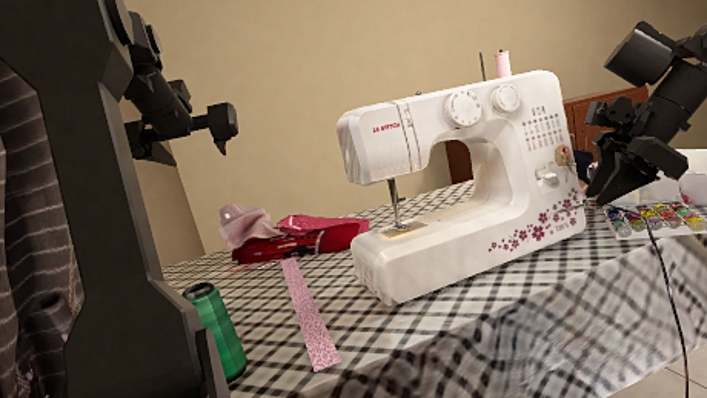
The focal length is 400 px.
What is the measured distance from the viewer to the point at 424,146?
548 millimetres

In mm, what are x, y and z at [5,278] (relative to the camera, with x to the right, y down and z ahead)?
(-369, 88, 475)

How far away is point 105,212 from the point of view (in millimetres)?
287

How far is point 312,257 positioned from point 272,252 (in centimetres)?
10.9

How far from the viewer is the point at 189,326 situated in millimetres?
276

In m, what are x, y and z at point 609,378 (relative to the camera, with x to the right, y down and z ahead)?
(0.378, 0.263, 0.537)

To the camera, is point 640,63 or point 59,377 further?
point 59,377

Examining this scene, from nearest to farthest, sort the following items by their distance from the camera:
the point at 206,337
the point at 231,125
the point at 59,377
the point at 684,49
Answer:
the point at 206,337
the point at 684,49
the point at 59,377
the point at 231,125

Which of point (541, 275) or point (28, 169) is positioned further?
point (28, 169)

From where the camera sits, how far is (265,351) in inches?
20.60

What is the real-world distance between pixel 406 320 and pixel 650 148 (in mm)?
361

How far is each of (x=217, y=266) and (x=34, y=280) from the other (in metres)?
0.44

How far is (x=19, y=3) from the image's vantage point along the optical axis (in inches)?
11.80

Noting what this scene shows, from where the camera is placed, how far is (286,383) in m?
0.44

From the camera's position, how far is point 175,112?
0.64m

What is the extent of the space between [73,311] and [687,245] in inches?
35.63

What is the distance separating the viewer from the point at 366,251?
0.58 meters
